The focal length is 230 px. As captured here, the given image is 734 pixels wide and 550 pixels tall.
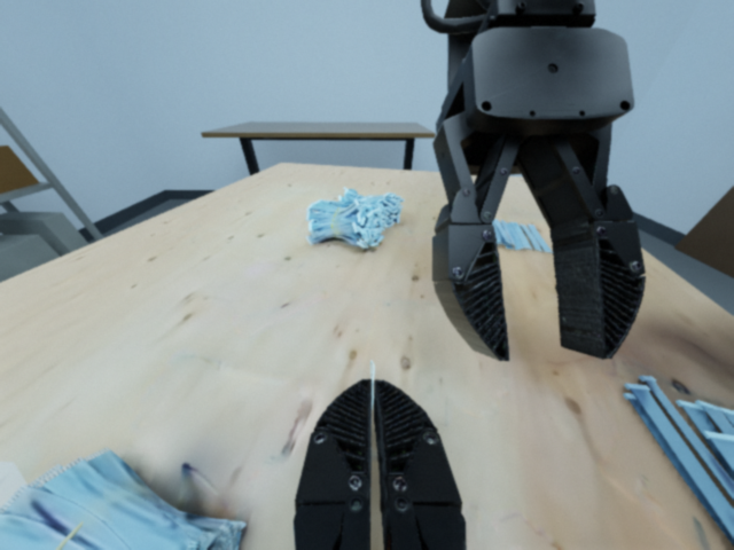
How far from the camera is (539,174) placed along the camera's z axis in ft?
0.459

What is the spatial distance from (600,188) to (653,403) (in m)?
0.159

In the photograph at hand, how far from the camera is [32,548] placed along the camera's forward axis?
9.1 centimetres

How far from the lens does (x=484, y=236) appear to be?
11.8cm

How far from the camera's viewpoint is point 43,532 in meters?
0.093

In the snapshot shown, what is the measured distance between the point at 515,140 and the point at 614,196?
2.39 inches

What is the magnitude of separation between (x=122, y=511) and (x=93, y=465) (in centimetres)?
4.1

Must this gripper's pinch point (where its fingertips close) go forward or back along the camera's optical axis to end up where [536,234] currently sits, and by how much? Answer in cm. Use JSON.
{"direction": "forward", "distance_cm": 22.0}

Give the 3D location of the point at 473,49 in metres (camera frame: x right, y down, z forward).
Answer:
(0.052, -0.110, 0.112)

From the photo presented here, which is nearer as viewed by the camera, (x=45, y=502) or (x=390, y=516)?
(x=390, y=516)

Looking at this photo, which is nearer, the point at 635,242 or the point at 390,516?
the point at 390,516

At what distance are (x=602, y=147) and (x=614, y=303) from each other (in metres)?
0.087

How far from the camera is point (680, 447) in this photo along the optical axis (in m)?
0.141

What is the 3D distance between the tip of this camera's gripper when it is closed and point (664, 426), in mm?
192

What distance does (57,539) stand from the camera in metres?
0.092

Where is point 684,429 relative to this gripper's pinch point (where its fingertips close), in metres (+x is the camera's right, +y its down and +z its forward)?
(0.201, 0.021, 0.002)

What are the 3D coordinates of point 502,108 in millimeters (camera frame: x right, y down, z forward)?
(65, -80, 110)

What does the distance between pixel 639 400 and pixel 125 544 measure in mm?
296

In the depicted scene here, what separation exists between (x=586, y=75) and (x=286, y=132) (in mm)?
1708

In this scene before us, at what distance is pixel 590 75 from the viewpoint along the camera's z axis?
0.369ft

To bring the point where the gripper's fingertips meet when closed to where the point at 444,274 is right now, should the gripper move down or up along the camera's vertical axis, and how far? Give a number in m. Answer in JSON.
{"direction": "up", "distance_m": 0.079}

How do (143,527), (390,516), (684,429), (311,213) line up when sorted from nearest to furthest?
(390,516)
(143,527)
(684,429)
(311,213)

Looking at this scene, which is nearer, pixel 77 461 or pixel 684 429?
pixel 77 461

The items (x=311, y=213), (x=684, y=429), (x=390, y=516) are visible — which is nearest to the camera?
(x=390, y=516)

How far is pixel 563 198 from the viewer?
0.435ft

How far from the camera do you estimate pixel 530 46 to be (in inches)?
4.44

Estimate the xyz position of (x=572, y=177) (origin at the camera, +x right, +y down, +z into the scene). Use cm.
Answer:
(11.0, -5.2, 12.2)
